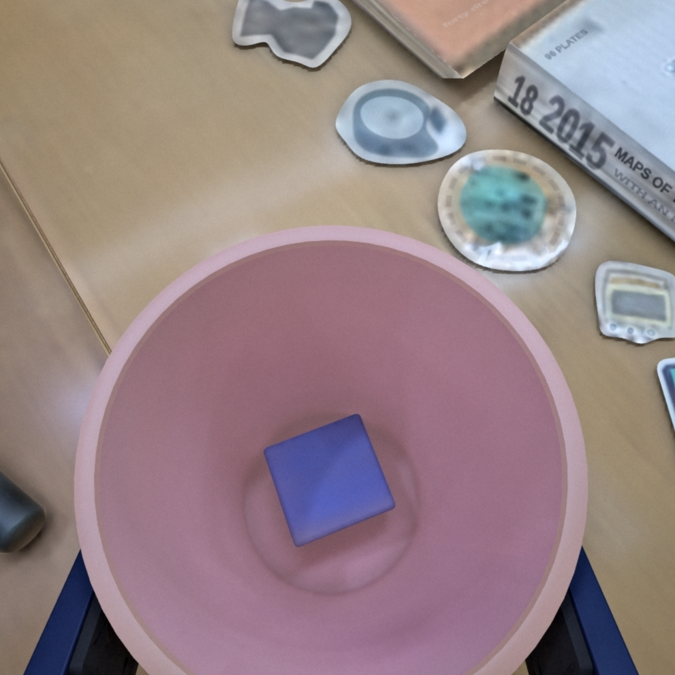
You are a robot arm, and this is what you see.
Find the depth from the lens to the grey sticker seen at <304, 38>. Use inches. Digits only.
11.0
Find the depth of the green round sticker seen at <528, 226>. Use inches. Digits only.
9.6
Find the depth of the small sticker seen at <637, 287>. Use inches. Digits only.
9.2
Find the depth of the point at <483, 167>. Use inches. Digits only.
10.0
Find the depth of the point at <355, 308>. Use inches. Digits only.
4.7
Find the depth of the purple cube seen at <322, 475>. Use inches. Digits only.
6.0
